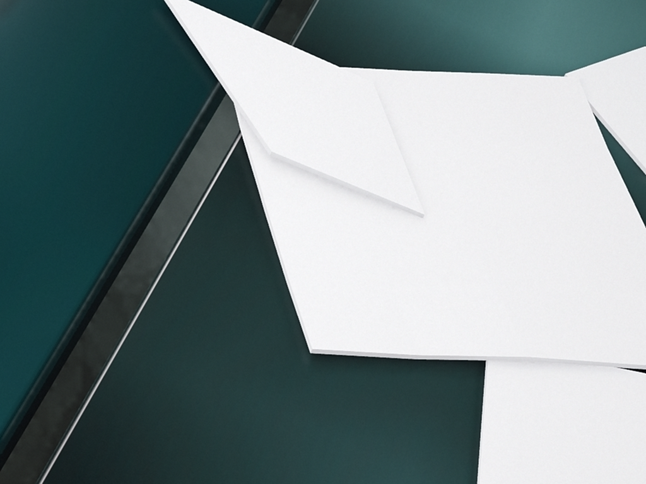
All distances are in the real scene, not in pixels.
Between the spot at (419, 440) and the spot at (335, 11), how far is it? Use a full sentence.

The spot at (335, 11) and the spot at (419, 440) sit about 228 mm from each other.

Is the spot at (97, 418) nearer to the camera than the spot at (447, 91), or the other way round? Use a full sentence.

Of the spot at (447, 91) and the spot at (97, 418), nearest the camera position is the spot at (97, 418).

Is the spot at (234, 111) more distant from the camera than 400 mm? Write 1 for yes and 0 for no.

1

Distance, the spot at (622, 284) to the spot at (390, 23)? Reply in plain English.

Straight-line distance, the spot at (622, 284) to the spot at (390, 23): 155 mm.

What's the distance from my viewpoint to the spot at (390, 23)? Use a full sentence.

The spot at (390, 23) lies at roughly 920 mm from the camera.

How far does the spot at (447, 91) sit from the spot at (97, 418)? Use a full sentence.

The direct distance between the spot at (97, 418) and the spot at (447, 91) works out to 243 mm.

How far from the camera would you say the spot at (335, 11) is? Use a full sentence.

Measured from the camera, the spot at (335, 11) is 914 mm away.

